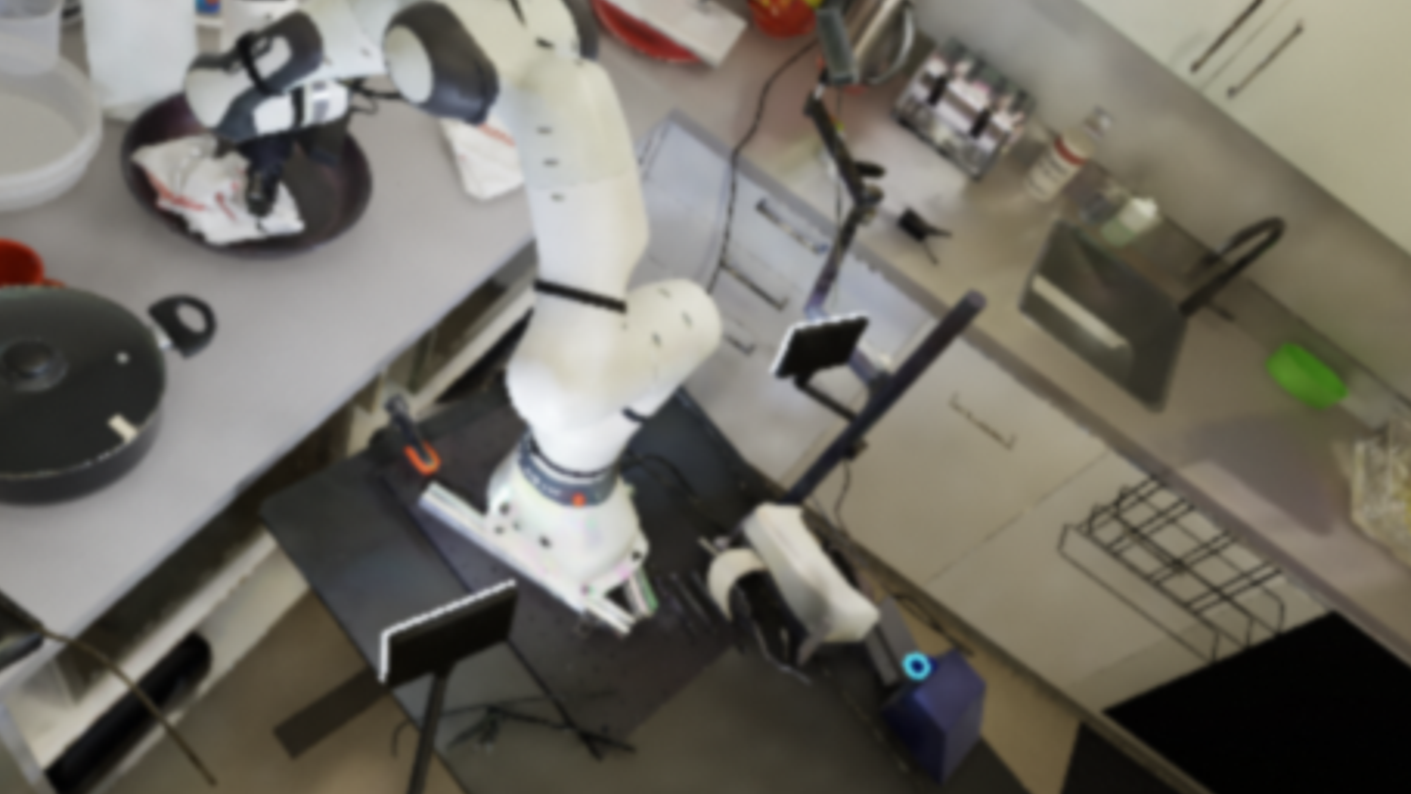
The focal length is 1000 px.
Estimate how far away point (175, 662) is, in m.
1.664
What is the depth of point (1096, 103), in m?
2.253
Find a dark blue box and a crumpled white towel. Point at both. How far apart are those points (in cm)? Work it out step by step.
Dark blue box: at (950, 690), depth ~ 136.1 cm
Crumpled white towel: at (224, 218), depth ~ 137.6 cm
Difference across the image ~ 118.7 cm
Depth difference = 137.6 - 136.1 = 1.5 cm
Straight-line distance = sqrt(difference across the image**2 + depth difference**2) = sqrt(118.7**2 + 1.5**2) = 118.7 cm
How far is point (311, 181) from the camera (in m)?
1.503
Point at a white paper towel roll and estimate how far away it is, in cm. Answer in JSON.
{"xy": [137, 29], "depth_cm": 131.3}
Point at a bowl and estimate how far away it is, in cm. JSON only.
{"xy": [38, 113], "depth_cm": 135.5}
